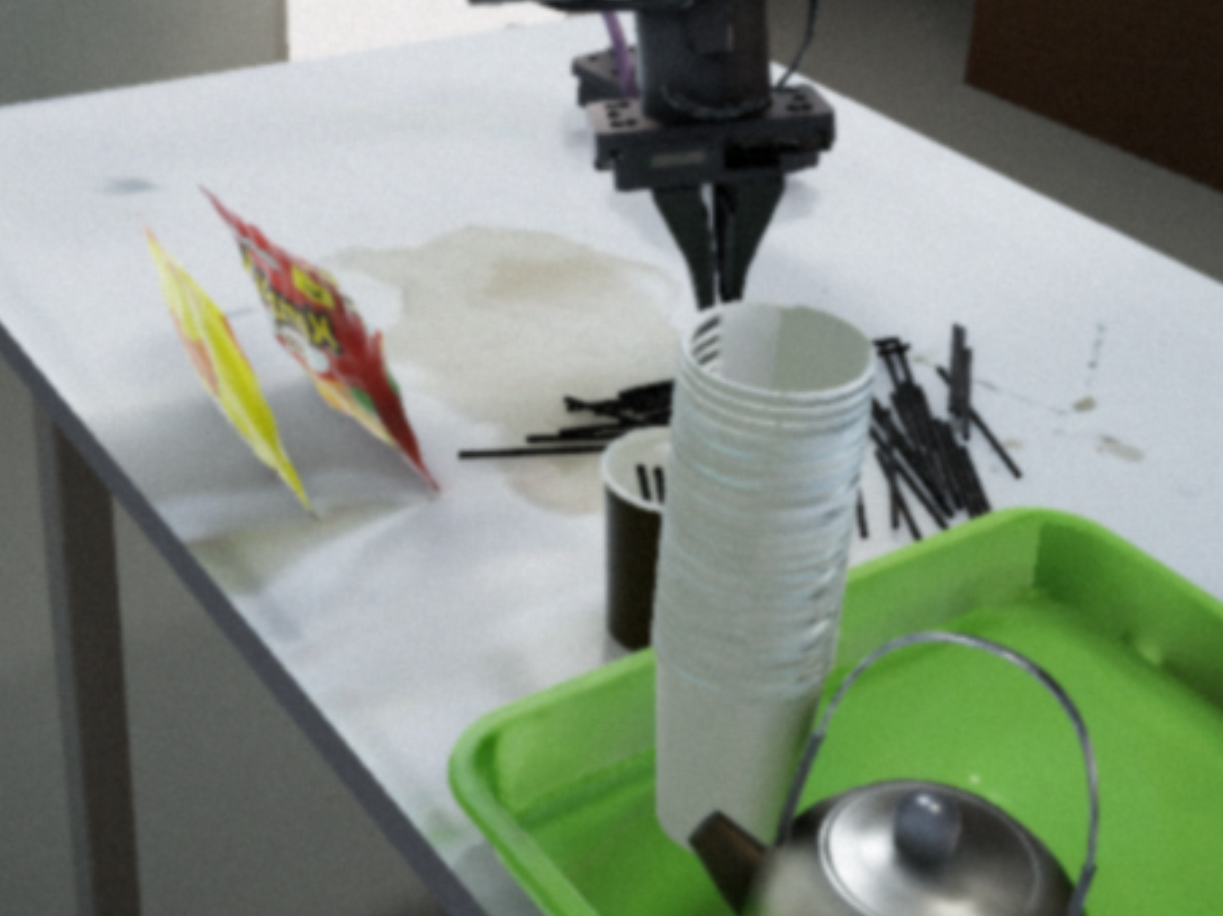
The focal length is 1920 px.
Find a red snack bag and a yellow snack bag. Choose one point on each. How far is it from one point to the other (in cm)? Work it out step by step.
Red snack bag: pixel (336, 374), depth ≈ 98.0 cm
Yellow snack bag: pixel (222, 347), depth ≈ 92.5 cm
Difference across the image ≈ 5.2 cm
Depth difference = 98.0 - 92.5 = 5.5 cm
Total distance = √(difference across the image² + depth difference²) = √(5.2² + 5.5²) = 7.6 cm
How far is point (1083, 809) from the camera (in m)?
0.804
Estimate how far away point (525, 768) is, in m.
0.792
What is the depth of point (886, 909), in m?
0.633
